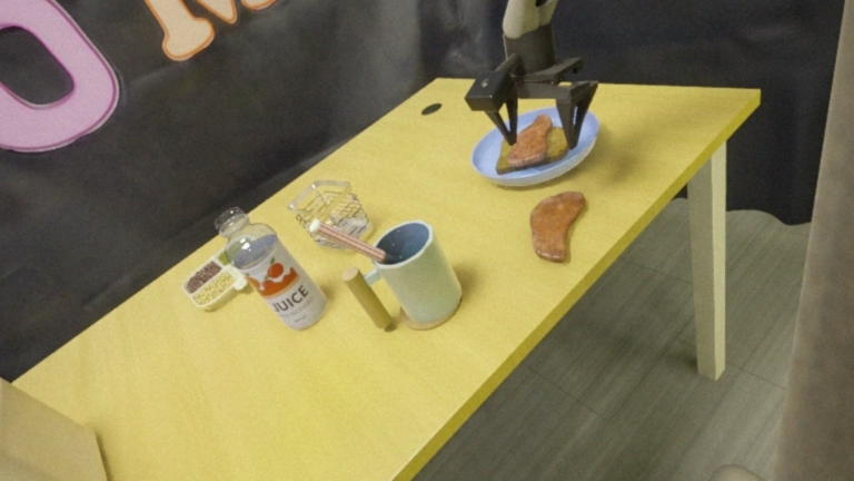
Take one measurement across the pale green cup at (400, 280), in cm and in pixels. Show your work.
Physical size ≈ 11.9 cm
Opposite edges: (359, 302), (446, 258)
Size in the image = √((446 − 359)² + (302 − 258)²) = 97 px
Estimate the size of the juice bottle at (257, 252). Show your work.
Physical size ≈ 19.7 cm
Opposite edges: (221, 213), (318, 319)
Size in the image = √((318 − 221)² + (319 − 213)²) = 144 px
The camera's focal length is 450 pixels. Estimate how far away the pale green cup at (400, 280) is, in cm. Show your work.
Depth = focal length × physical size / size in the image = 450 × 11.9 / 97 = 55.2 cm
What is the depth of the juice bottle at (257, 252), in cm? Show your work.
Depth = focal length × physical size / size in the image = 450 × 19.7 / 144 = 61.6 cm
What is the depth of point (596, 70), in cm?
143.4
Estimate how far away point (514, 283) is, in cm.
56.1
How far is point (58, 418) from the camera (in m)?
0.598
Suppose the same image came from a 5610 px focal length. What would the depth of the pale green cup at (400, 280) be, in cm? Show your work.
Depth = focal length × physical size / size in the image = 5610 × 11.9 / 97 = 688.2 cm
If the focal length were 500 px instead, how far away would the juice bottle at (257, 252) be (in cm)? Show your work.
Depth = focal length × physical size / size in the image = 500 × 19.7 / 144 = 68.4 cm
